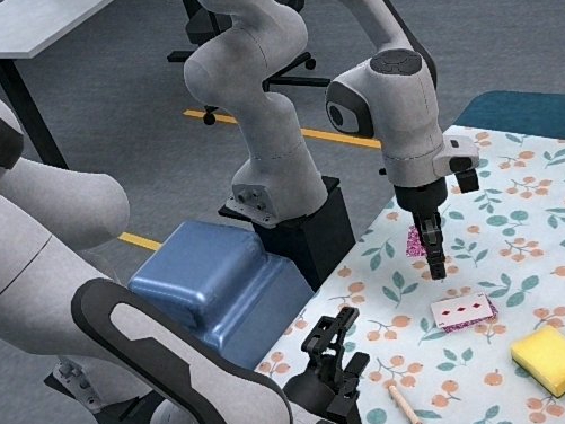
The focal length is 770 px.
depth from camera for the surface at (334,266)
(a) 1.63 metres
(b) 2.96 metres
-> a
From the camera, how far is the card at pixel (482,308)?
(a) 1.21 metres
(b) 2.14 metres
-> a
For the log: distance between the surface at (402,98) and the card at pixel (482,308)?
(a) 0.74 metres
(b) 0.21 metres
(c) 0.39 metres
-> c
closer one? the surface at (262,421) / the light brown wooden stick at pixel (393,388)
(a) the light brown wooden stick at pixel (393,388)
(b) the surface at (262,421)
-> b
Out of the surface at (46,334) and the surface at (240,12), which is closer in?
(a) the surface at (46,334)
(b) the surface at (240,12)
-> a
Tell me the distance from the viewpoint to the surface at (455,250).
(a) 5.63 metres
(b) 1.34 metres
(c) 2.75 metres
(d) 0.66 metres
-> b
